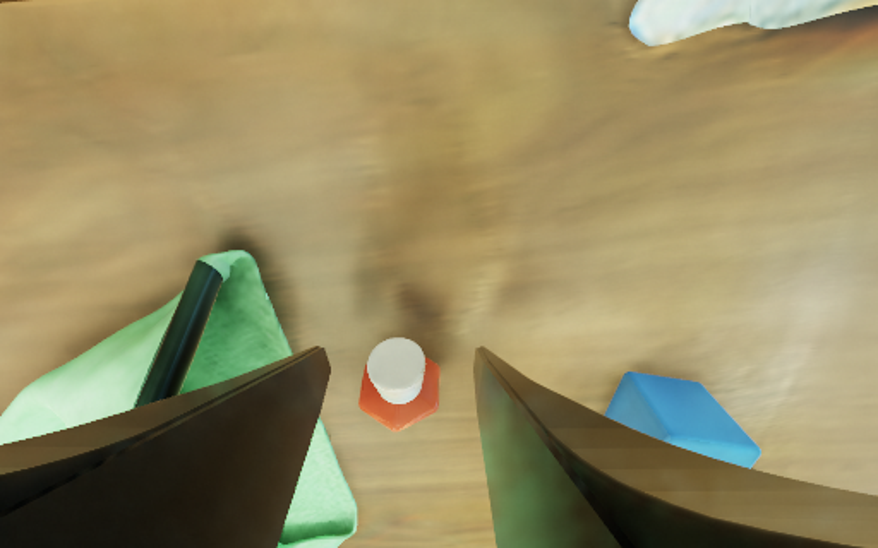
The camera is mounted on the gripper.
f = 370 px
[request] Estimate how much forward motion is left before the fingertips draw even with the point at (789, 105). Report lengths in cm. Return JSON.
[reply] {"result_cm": 3.6}
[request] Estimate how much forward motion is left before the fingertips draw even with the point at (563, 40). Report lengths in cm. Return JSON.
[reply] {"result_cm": 4.0}
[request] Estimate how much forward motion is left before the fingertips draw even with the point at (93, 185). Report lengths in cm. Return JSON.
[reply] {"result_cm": 3.1}
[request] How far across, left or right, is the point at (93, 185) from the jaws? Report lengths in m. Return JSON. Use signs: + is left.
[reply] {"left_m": 0.090}
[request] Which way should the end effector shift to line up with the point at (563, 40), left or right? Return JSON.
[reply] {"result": "right"}
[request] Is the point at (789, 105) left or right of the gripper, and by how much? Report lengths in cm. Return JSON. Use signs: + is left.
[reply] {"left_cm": -10.4}
